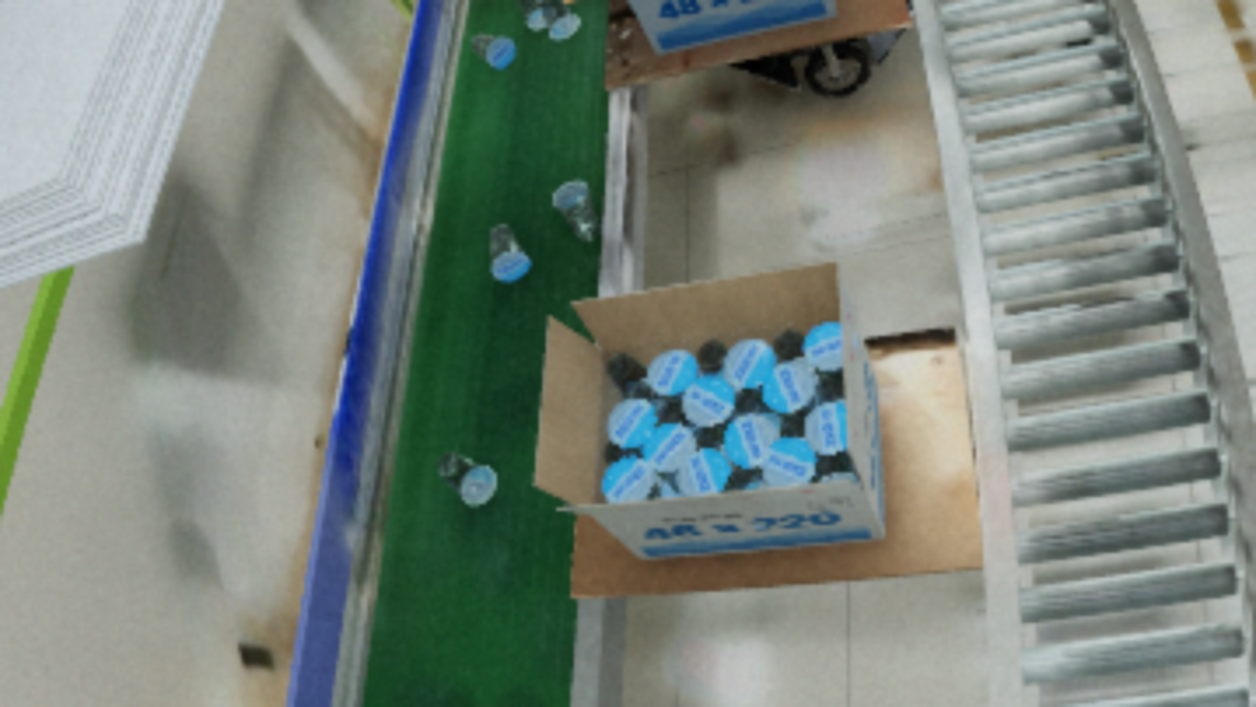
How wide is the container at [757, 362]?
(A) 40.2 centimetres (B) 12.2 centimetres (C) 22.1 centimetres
A

